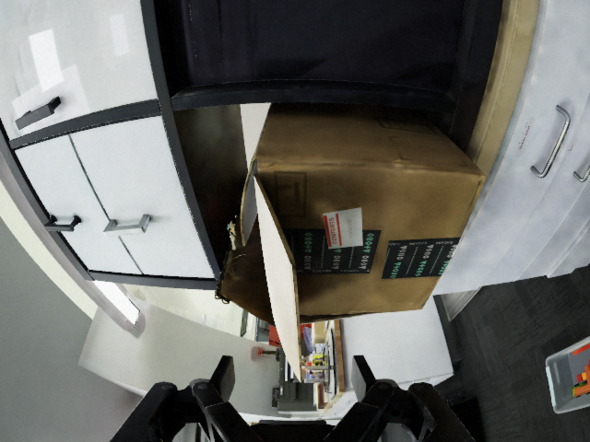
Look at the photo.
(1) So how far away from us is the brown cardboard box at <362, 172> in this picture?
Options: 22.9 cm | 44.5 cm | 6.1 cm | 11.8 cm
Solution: 22.9 cm
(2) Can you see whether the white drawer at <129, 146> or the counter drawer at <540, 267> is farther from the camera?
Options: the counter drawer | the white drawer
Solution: the counter drawer
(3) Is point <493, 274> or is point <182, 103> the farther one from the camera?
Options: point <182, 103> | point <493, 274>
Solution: point <493, 274>
